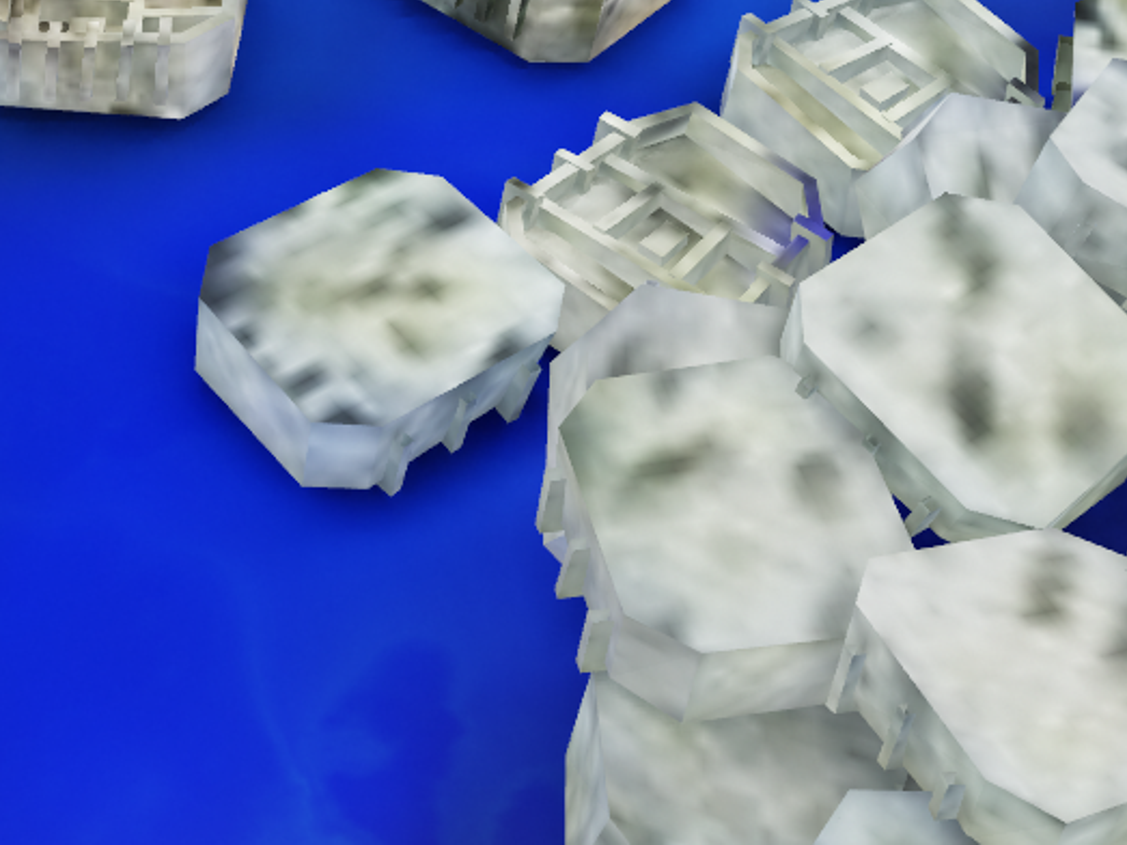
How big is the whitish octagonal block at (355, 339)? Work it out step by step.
Real span ≈ 4.9 cm
Opposite edges: (254, 433), (488, 217)
Span in pixels = √((488 − 254)² + (433 − 217)²) = 318 px
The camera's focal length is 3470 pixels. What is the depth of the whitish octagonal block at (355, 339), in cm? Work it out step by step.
Depth = focal length × real span / span in pixels = 3470 × 4.9 / 318 = 53.5 cm
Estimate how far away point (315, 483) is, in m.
0.50
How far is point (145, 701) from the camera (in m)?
0.47
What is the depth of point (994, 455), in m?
0.46
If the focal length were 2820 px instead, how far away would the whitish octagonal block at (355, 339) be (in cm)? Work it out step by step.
Depth = focal length × real span / span in pixels = 2820 × 4.9 / 318 = 43.5 cm
